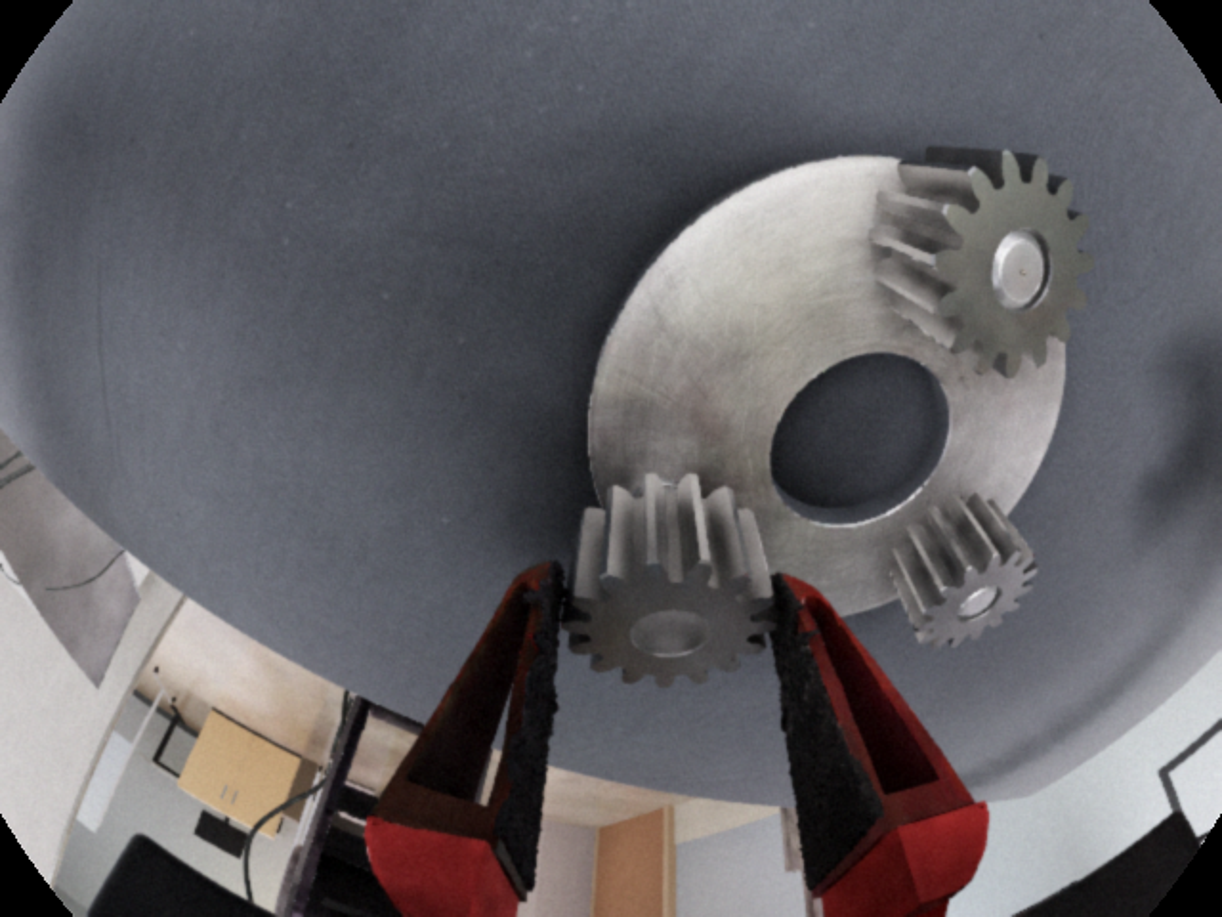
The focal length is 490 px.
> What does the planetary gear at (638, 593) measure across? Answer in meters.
The real width of the planetary gear at (638, 593) is roughly 0.038 meters.
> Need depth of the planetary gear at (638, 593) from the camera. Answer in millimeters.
The z-distance from the camera to the planetary gear at (638, 593) is 83 millimeters.
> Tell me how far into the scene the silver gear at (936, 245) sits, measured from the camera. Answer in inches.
In camera coordinates, the silver gear at (936, 245) has a depth of 2.4 inches.
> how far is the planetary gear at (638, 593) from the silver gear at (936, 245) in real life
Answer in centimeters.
The direct distance between the silver gear at (936, 245) and the planetary gear at (638, 593) works out to 7.8 centimeters.
